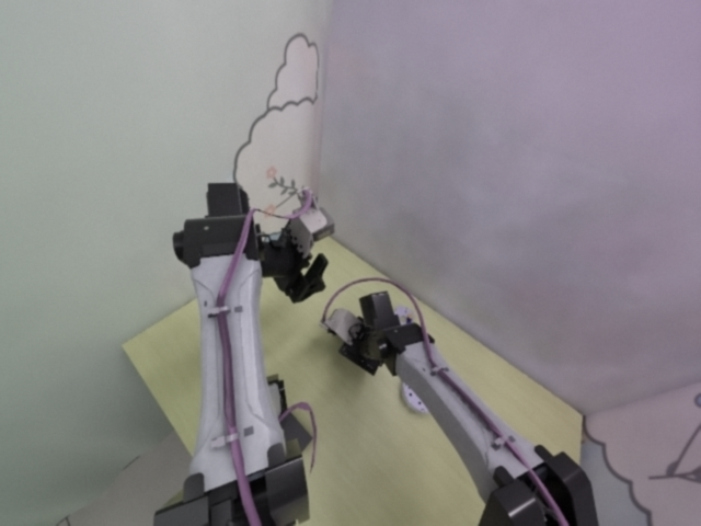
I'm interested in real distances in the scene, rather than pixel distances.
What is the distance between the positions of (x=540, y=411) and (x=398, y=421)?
40.8cm

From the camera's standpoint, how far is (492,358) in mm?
736

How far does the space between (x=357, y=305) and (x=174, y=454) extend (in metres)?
1.046

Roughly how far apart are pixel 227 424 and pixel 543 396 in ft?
2.823

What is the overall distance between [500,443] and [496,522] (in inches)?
2.25

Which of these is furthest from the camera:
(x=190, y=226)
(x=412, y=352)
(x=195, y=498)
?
(x=412, y=352)

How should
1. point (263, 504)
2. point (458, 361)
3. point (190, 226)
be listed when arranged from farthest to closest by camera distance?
point (458, 361) → point (190, 226) → point (263, 504)

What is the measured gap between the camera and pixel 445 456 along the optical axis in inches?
21.96

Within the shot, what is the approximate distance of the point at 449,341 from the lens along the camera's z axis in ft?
2.460

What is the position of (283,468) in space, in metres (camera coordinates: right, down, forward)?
(-0.047, 0.144, 0.170)

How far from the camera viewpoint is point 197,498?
0.508 feet

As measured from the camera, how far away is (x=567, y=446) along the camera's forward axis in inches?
24.20

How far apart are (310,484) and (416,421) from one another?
0.890ft

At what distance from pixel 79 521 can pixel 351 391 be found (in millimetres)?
1173

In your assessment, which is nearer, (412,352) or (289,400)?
(412,352)

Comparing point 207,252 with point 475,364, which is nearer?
point 207,252

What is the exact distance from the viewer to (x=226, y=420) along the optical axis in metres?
0.173

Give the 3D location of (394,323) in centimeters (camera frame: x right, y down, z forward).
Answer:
(8.3, 11.4, 45.6)

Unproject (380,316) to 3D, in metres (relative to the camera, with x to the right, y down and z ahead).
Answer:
(0.056, 0.099, 0.453)

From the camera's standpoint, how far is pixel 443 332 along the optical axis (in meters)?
0.766

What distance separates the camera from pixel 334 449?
20.94 inches

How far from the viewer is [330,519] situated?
0.463 meters

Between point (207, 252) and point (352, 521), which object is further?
point (352, 521)
